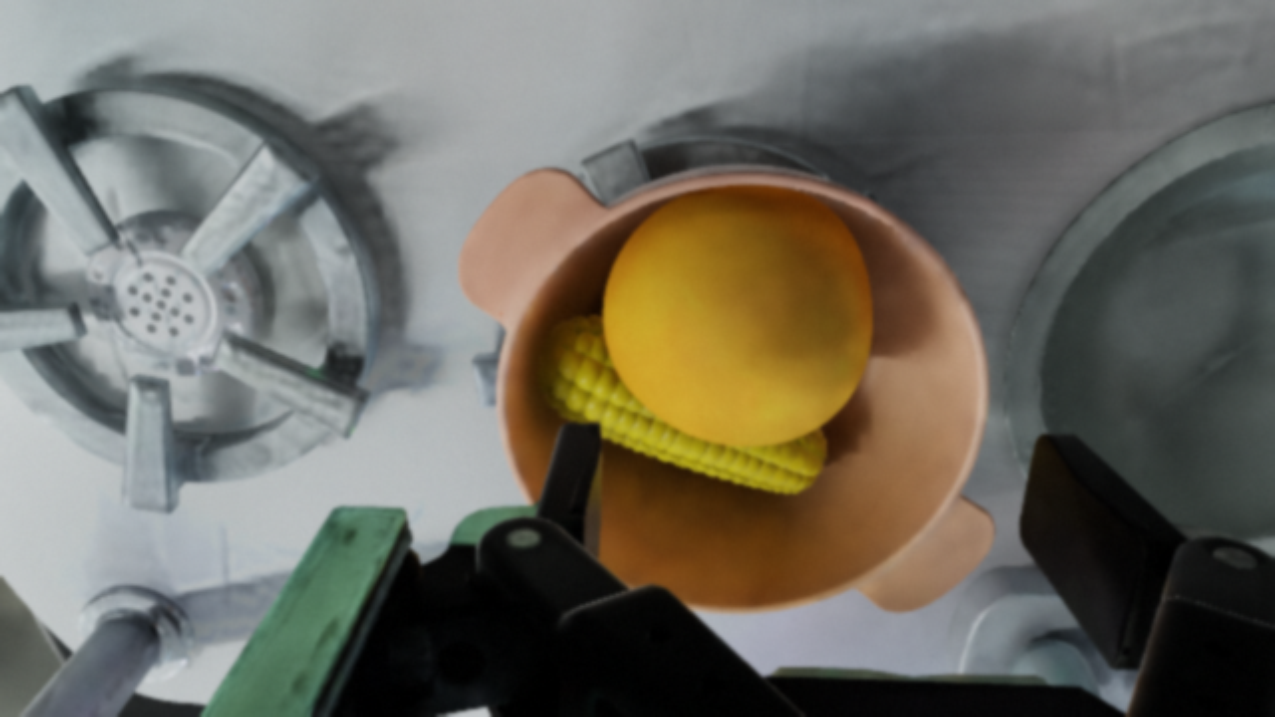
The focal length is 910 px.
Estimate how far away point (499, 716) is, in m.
0.119
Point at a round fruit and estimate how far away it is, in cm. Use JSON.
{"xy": [734, 299], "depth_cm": 19.6}
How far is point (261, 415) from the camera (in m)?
0.315
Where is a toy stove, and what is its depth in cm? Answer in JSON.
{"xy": [146, 283], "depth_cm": 28.5}
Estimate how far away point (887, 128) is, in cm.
27.4
